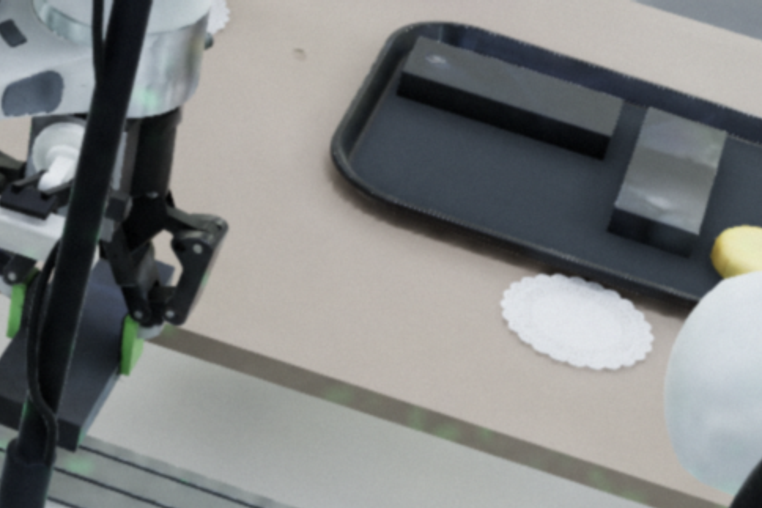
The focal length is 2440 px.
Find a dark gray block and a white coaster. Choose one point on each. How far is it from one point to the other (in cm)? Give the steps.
Dark gray block: at (643, 214), depth ≈ 159.9 cm
White coaster: at (580, 309), depth ≈ 153.6 cm
Gap in the image plane ≈ 8.0 cm
Depth gap = 159.9 − 153.6 = 6.3 cm
Straight-line distance = √(gap in the image plane² + depth gap²) = √(8.0² + 6.3²) = 10.2 cm
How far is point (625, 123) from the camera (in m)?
1.74
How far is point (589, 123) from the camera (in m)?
1.68
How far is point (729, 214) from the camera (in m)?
1.66
